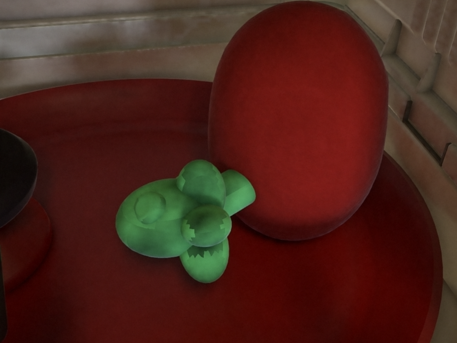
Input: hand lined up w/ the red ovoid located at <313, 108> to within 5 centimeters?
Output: Yes
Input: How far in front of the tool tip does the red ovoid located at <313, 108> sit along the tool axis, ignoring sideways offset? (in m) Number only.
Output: 0.080
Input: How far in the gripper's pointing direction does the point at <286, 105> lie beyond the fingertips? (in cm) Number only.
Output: 8.0
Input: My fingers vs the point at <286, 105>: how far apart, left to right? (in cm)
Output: 1.1 right
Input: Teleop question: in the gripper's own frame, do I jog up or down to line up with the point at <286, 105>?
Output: up
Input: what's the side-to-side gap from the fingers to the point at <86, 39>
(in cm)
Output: 9.6 left
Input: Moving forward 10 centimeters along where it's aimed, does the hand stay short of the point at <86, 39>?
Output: Yes
